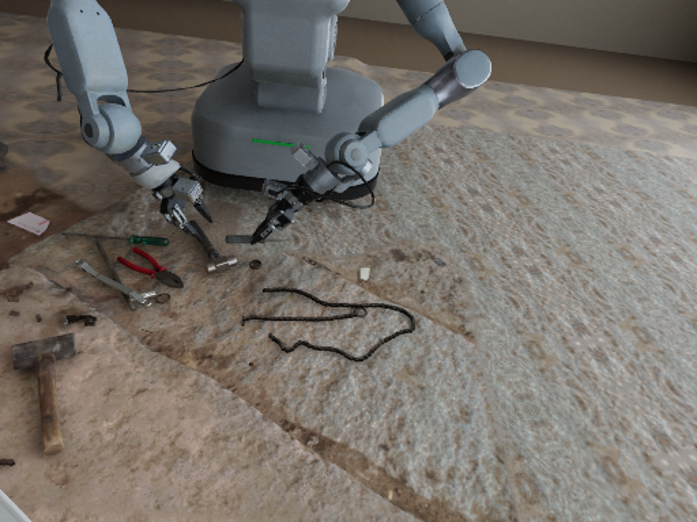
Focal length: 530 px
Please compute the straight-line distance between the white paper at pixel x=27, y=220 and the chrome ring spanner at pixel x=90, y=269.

0.40 metres.

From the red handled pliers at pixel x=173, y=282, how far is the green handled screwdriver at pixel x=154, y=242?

0.16 metres.

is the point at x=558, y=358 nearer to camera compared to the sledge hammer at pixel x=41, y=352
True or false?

False.

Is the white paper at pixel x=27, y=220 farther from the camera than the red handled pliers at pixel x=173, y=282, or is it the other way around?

The white paper.

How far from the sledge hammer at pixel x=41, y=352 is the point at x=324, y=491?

0.59 metres.

